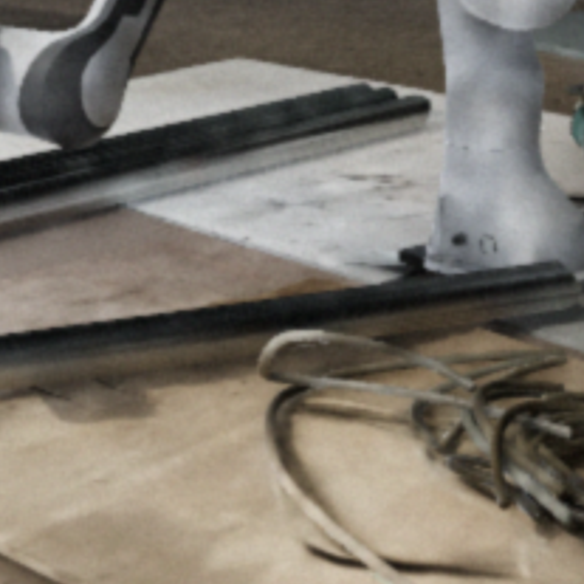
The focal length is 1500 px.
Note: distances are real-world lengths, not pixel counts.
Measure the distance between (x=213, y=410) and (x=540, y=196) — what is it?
21.36 inches

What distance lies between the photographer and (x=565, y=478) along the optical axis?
1213 millimetres

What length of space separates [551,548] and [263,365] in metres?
0.323

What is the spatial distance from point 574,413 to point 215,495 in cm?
32.3

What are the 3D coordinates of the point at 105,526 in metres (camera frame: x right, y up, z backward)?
(-0.146, -0.184, -1.170)

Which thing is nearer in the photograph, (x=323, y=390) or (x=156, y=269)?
(x=323, y=390)

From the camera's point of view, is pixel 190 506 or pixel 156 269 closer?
pixel 190 506

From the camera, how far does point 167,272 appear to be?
1.791 meters

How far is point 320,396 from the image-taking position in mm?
1418

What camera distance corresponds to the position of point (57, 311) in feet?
5.438

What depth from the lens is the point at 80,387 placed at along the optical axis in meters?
1.425

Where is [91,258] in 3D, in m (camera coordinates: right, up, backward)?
(-0.247, 0.042, -1.842)

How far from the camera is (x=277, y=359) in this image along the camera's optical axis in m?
1.502

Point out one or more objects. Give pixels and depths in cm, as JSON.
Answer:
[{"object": "coiled cable", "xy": [537, 469], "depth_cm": 117.7}, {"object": "dark grey metal pipe", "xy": [71, 351], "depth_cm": 141.2}]

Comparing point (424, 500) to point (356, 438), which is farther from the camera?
point (356, 438)

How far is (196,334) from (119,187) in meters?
0.622

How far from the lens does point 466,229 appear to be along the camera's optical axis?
175.4 cm

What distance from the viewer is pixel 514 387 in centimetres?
136.5
